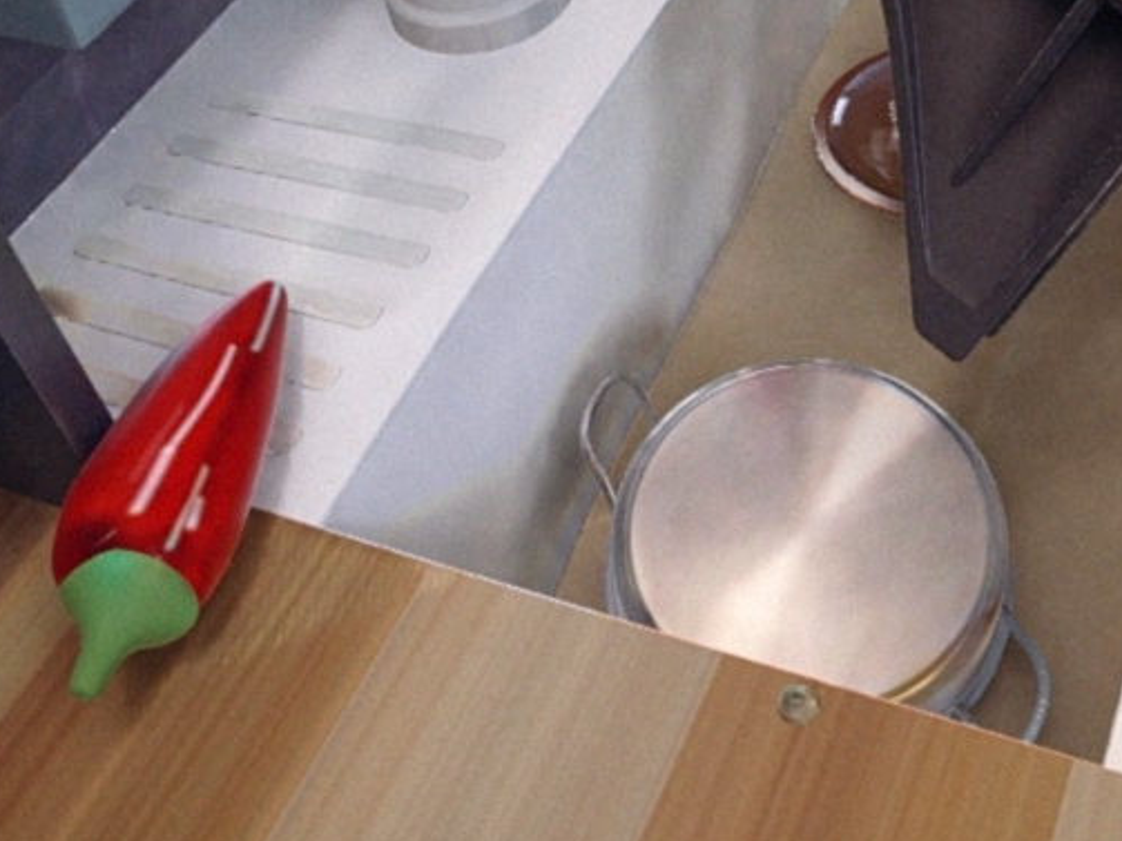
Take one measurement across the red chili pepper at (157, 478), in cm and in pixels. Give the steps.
Real span: about 3.0 cm
Edges: (100, 443), (243, 530)
Span in pixels = sqrt((243 - 100)^2 + (530 - 443)^2) = 167 px
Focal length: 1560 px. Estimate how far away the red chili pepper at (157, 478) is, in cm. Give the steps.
Distance from the camera = focal length * real span / span in pixels = 1560 * 3.0 / 167 = 28.0 cm
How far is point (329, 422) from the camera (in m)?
0.316
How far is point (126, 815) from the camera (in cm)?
26.2
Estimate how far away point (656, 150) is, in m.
0.418
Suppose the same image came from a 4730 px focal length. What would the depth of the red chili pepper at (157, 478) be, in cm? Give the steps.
Distance from the camera = focal length * real span / span in pixels = 4730 * 3.0 / 167 = 85.0 cm
